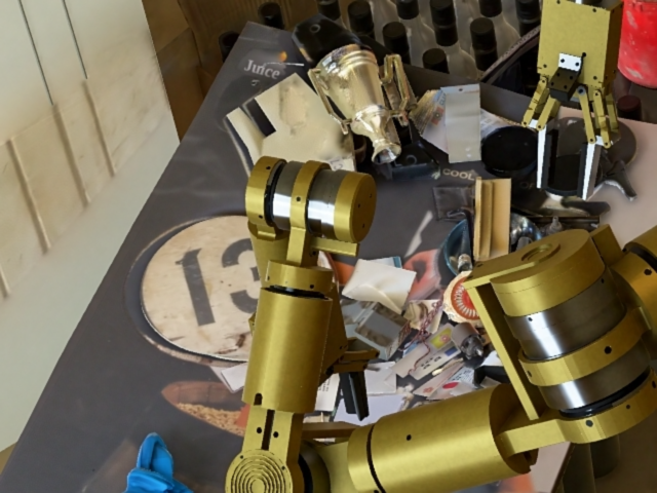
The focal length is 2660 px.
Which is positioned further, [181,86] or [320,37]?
[181,86]

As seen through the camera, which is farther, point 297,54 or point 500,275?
point 297,54

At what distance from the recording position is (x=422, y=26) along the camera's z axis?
357.9 centimetres

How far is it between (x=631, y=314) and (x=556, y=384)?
8.6cm

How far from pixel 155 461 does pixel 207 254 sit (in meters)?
0.31

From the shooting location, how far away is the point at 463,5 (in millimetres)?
3601

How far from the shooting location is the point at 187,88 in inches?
139.13

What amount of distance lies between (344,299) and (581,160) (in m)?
0.32

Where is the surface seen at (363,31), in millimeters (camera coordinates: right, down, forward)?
(47, -284, 3521)

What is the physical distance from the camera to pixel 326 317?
2.38 m

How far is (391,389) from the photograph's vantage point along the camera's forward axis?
2.99m

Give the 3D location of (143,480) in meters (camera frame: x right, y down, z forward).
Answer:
(-0.201, 0.253, 2.885)

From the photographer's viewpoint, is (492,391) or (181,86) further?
(181,86)

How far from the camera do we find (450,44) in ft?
11.52

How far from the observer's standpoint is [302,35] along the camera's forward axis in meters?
3.29

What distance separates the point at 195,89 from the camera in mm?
3545

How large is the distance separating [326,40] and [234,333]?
43.6 centimetres
